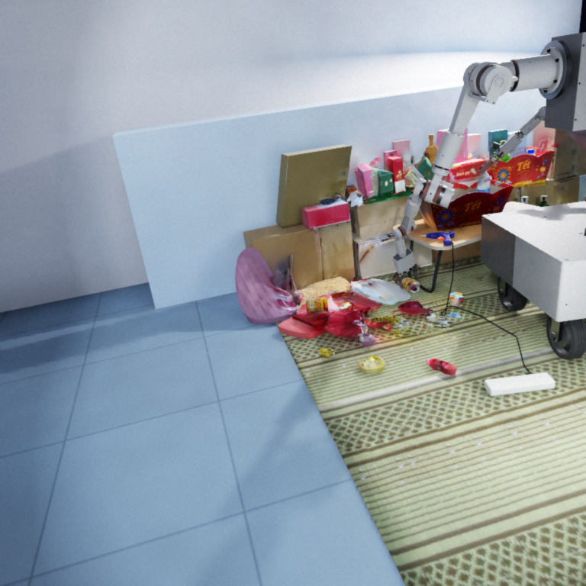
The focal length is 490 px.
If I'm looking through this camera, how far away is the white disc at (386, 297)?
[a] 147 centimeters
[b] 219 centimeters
[b]
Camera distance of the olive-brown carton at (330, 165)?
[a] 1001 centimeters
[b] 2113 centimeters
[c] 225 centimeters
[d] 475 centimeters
[c]
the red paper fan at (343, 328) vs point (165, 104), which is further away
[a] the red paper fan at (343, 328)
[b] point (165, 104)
[b]
